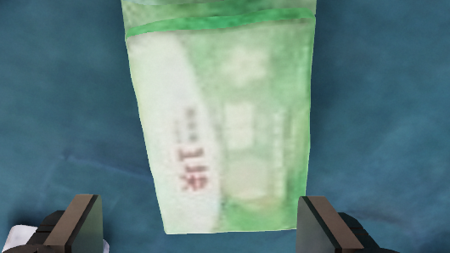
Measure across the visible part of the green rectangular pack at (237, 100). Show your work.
Physical size ≈ 6.6 cm
Edges: (137, 100), (310, 100)
Apparent size = 310 − 137 = 173 px
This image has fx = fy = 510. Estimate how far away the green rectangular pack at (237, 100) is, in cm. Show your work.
Depth = focal length × physical size / apparent size = 510 × 6.6 / 173 = 19.5 cm
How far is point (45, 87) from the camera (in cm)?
24.3
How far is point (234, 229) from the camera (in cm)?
24.3
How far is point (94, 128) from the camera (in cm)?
25.8
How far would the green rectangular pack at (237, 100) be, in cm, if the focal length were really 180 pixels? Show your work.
Depth = focal length × physical size / apparent size = 180 × 6.6 / 173 = 6.9 cm
